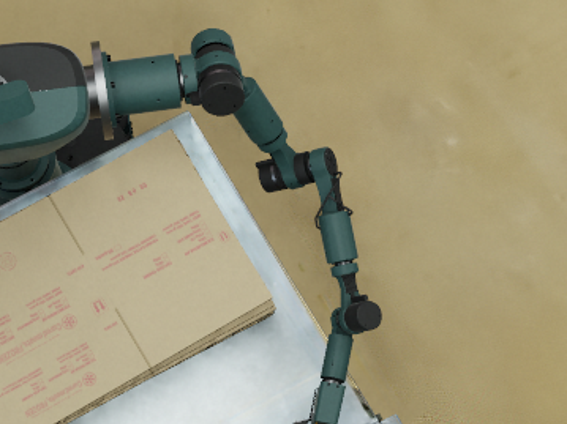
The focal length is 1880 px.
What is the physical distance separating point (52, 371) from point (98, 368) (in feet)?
0.264

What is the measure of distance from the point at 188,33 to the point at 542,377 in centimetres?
116.3

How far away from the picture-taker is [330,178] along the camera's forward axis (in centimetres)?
342.5

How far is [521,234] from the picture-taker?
14.406 feet

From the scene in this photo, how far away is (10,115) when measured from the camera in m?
2.928

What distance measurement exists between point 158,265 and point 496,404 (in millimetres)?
1201

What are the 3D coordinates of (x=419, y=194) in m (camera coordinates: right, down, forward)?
(0.319, -0.041, 4.405)

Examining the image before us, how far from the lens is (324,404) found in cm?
334.6

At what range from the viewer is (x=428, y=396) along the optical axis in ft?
14.055

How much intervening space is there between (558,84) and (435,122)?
0.315 meters

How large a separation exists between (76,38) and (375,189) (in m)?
0.790

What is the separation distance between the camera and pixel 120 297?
336.7cm

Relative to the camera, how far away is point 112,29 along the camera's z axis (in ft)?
14.687

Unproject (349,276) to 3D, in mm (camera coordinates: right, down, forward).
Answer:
(121, 118, 3433)

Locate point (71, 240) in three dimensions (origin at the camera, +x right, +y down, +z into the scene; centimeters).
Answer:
(-38.0, 5.1, 338.8)

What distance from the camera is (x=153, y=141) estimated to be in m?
3.441

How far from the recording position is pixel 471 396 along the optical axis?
428.8cm
